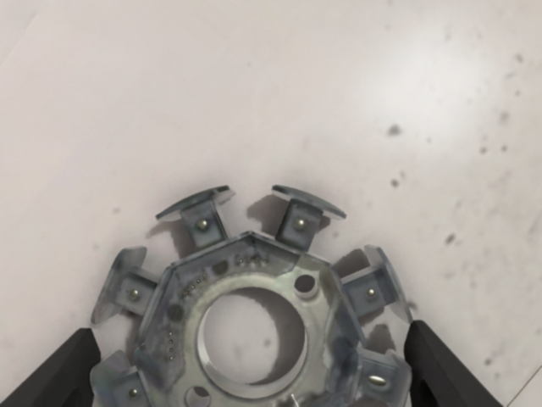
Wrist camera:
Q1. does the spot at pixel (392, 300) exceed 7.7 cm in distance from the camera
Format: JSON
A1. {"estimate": true}

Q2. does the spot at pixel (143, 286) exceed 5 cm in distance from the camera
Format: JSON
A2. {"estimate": true}

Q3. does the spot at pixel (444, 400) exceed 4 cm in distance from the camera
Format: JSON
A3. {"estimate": true}

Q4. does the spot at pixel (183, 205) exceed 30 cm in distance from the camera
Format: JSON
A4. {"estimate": false}

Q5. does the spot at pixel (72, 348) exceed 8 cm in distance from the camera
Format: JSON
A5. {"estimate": true}

